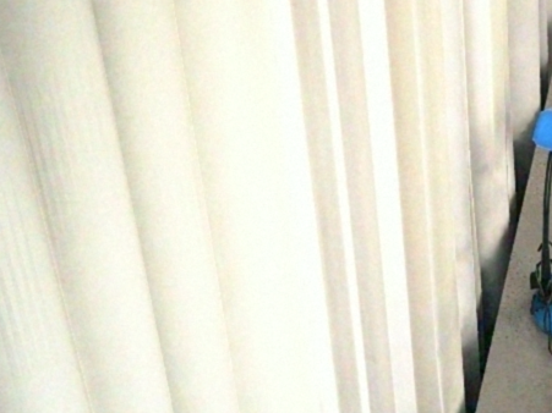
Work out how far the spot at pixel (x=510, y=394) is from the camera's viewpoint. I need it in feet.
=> approximately 11.3ft
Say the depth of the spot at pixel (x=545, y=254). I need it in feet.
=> approximately 11.3ft
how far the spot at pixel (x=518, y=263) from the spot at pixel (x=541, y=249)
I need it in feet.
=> approximately 0.5ft
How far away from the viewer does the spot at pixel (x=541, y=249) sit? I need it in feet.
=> approximately 11.3ft
